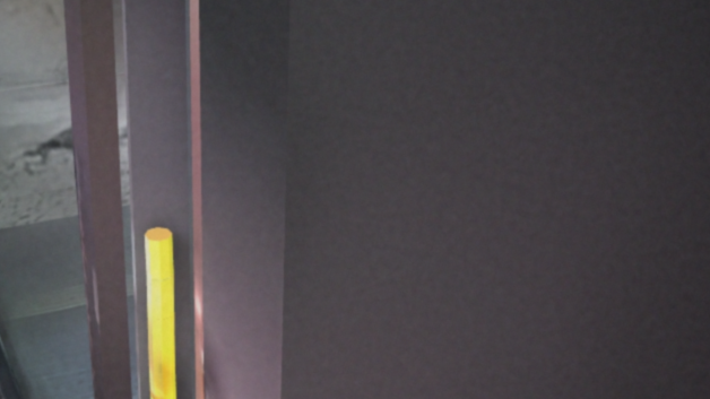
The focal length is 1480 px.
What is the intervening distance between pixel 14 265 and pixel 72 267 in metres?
0.084

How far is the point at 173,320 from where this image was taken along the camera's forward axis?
4.056 feet

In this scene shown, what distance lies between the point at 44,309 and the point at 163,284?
2.790 ft

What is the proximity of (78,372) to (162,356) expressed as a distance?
0.708 meters

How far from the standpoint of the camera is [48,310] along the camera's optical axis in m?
2.006

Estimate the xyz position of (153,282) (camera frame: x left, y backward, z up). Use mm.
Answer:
(164, -1203, -67)

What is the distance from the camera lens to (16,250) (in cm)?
214.9

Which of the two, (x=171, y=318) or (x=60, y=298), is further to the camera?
(x=60, y=298)

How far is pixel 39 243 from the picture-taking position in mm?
2169

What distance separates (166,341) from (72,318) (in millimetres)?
792

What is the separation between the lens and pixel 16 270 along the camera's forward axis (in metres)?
2.098

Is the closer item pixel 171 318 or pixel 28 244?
pixel 171 318

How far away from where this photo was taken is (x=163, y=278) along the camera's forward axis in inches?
47.28

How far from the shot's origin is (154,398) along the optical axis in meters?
1.272

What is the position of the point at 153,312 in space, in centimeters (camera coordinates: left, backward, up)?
(16.6, -122.0, -9.3)

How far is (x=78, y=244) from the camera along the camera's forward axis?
7.112 feet

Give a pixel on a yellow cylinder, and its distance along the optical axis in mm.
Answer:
(155, 249), 1187 mm

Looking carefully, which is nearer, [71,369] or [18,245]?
[71,369]
